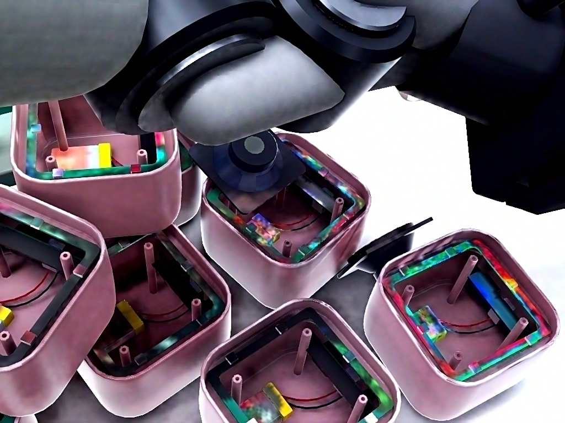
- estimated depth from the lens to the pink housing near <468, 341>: 449 mm
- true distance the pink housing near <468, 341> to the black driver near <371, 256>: 81 mm
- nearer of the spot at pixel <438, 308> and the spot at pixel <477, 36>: the spot at pixel <477, 36>
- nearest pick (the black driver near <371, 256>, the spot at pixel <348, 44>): the spot at pixel <348, 44>
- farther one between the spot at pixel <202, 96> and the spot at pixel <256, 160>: the spot at pixel <256, 160>
